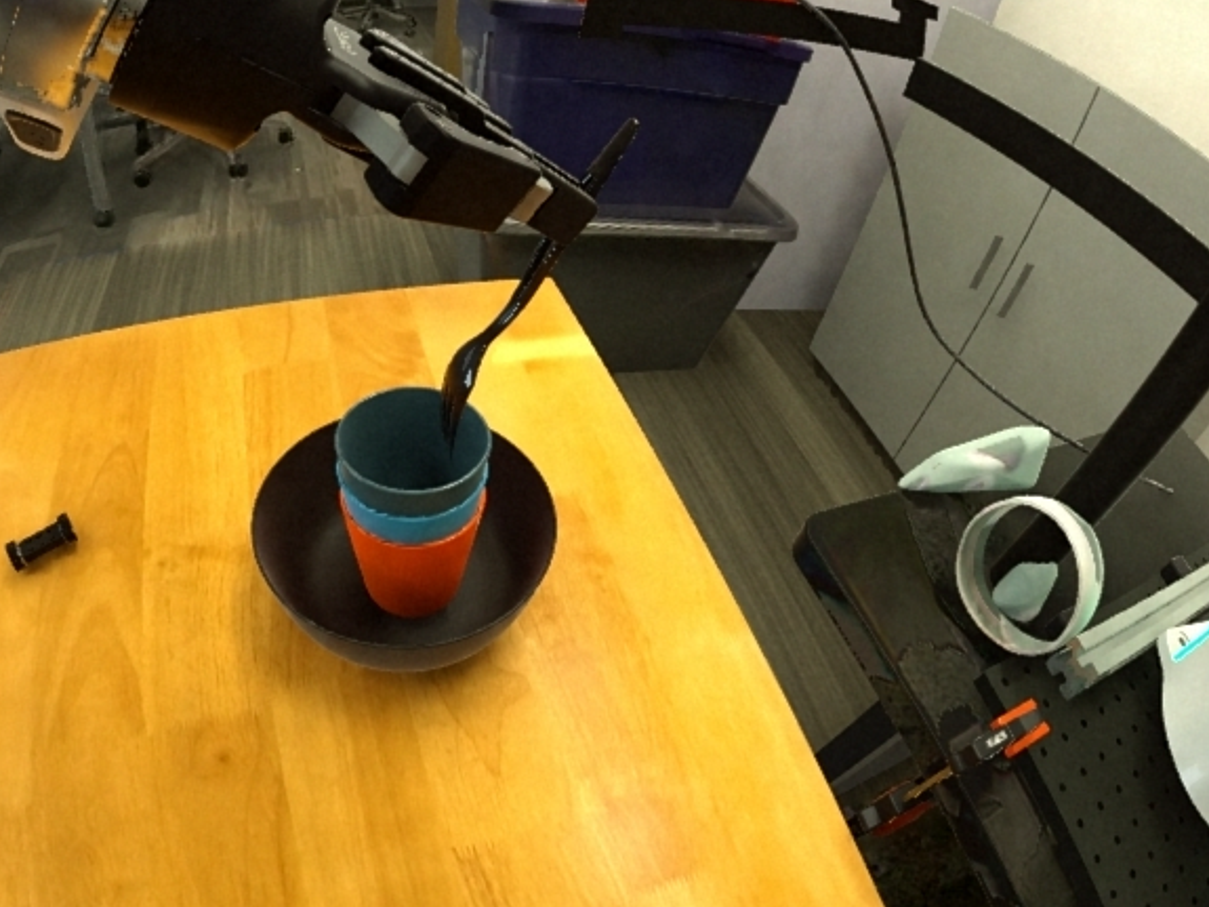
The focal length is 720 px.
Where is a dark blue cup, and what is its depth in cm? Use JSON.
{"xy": [394, 426], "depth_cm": 37.8}
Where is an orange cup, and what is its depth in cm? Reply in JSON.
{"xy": [383, 571], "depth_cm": 37.1}
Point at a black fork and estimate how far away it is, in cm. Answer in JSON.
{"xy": [535, 274], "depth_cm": 28.0}
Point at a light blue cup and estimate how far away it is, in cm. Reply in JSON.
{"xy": [434, 525], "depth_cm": 34.0}
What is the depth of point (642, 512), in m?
0.50
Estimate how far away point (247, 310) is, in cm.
59.4
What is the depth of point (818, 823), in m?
0.37
